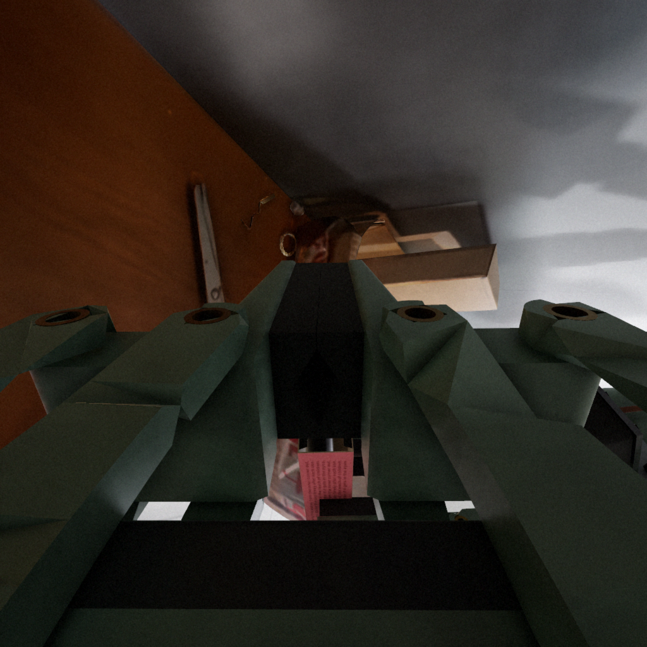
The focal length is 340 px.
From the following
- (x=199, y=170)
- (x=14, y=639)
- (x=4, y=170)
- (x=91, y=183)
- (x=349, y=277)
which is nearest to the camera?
(x=14, y=639)

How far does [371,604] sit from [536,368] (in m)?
0.035

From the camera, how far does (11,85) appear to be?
0.546 ft

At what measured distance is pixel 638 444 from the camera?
12.0cm

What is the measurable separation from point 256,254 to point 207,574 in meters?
0.310

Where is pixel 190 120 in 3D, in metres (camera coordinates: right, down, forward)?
(-0.097, -0.147, 0.245)

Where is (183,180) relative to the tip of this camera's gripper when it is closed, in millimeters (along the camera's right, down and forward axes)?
(-102, -97, 145)

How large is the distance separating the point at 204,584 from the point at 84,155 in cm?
24.6

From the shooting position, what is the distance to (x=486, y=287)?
0.981 feet

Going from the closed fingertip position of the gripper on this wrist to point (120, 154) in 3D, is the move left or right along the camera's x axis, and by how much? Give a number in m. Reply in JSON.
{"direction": "left", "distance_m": 0.126}

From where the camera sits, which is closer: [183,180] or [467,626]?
[467,626]

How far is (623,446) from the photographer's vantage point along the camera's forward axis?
0.124 meters

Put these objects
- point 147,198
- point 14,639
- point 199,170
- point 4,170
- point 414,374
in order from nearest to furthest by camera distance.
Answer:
point 14,639 < point 414,374 < point 4,170 < point 147,198 < point 199,170

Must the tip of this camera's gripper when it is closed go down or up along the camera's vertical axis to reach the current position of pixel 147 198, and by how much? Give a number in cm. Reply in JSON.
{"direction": "up", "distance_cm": 7.7}

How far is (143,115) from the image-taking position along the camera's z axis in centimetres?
21.8

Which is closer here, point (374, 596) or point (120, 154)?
point (374, 596)

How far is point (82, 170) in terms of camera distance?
19.4cm

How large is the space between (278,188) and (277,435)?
0.308 m

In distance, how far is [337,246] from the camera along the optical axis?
1.016 ft

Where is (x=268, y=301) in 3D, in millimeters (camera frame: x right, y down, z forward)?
(-11, -4, 65)

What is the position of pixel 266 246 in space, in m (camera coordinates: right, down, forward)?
(-0.054, -0.074, 0.324)

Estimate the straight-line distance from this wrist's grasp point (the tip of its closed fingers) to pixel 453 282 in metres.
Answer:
0.222

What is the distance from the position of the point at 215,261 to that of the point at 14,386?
0.144m

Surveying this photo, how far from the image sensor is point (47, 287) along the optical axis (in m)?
0.188

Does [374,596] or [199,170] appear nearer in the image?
[374,596]

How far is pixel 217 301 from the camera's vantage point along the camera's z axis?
274mm

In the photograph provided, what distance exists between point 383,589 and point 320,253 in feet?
1.021
